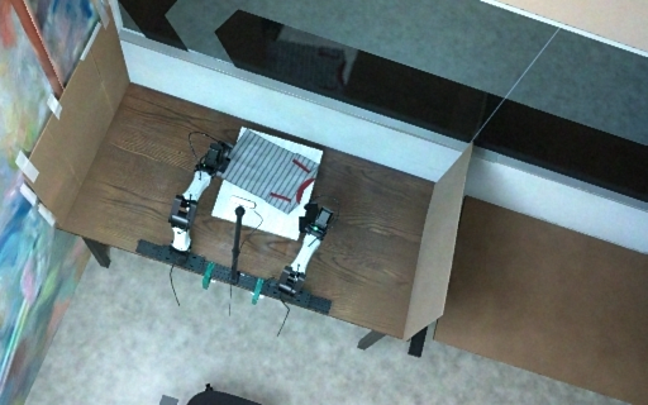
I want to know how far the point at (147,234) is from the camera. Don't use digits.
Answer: two hundred ninety-six centimetres
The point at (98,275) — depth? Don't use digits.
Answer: three hundred sixty centimetres
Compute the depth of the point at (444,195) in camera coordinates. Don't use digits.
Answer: two hundred ninety-five centimetres
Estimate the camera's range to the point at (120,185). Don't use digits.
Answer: three hundred three centimetres
